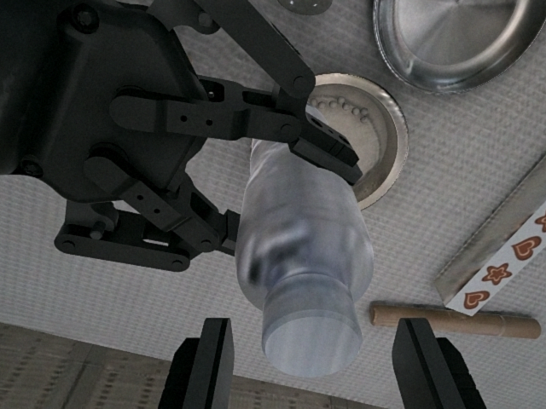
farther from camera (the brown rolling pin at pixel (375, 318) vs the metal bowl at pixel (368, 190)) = The brown rolling pin.
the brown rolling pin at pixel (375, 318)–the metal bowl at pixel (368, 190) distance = 7.6 in.
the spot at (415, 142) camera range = 14.0 in.
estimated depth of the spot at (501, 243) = 14.6 in.
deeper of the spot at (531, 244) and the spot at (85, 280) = The spot at (85, 280).
